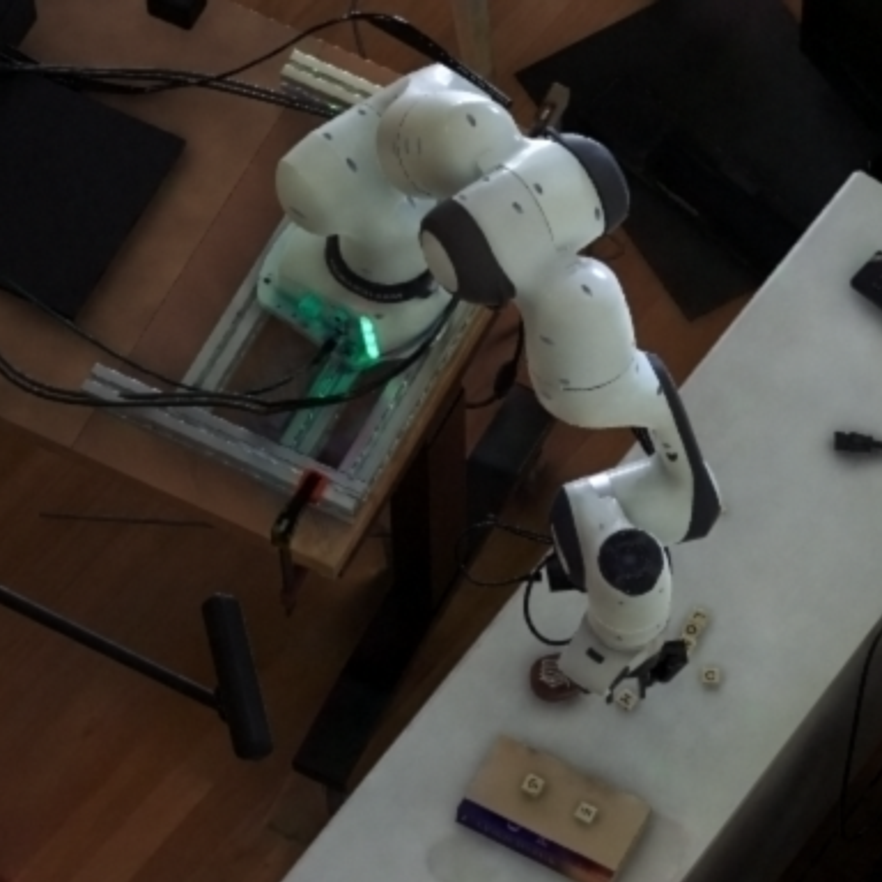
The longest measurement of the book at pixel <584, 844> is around 0.6 ft.
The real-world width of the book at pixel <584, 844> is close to 0.4 ft.
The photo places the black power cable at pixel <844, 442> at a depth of 15.4 ft.
